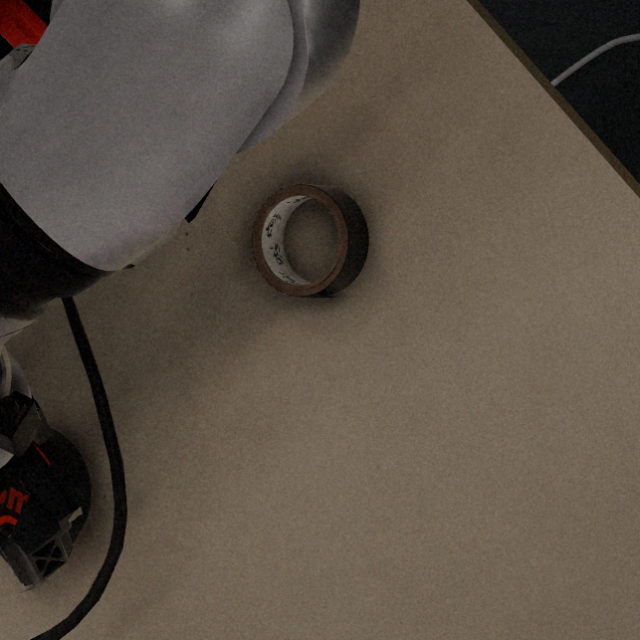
Work out how far the black tape roll seen at (345, 267) is from the camera's viewpoint.
It's 596 mm away.
Please compute the straight-line distance between the black tape roll seen at (345, 267) and the spot at pixel (157, 178).
Close to 212 mm.
Please report the distance between the lens and the spot at pixel (629, 403).
Its depth is about 557 mm.
If you measured from the camera, would the spot at pixel (157, 178) or the spot at pixel (176, 319) be closer?
The closer one is the spot at pixel (157, 178).
I need to know which of the spot at pixel (18, 242) and the spot at pixel (232, 425) is farther from the camera.
Farther: the spot at pixel (232, 425)
The spot at pixel (229, 72) is how far from the camera?
It's 375 mm away.
Q: distance between the spot at pixel (232, 425) and the spot at pixel (229, 72)?
Roughly 293 mm in a straight line.
Report the point-to-point distance between the spot at pixel (18, 242) and the spot at pixel (176, 453).
About 270 mm.
